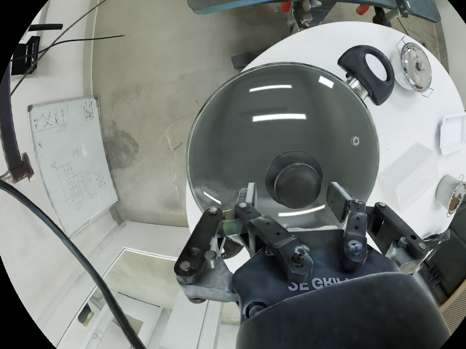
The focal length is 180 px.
- sideways offset of the small low steel pot located at (403,80) from fingertips: right 24.2 cm
- left or right from the jaws to the translucent cover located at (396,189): right
- Wrist-cam up/down from the gripper's centerline toward the small low steel pot located at (403,80): up
- point (417,122) lateral side vs the fingertips: right
- the large black pot located at (358,64) vertical alignment error from the tool axis, hand camera: up 13.5 cm
- the translucent cover vertical offset from gripper line, end-effector frame: down 5.0 cm
- fingertips to point (361,72): right 8.7 cm, up 12.5 cm, forward 4.5 cm
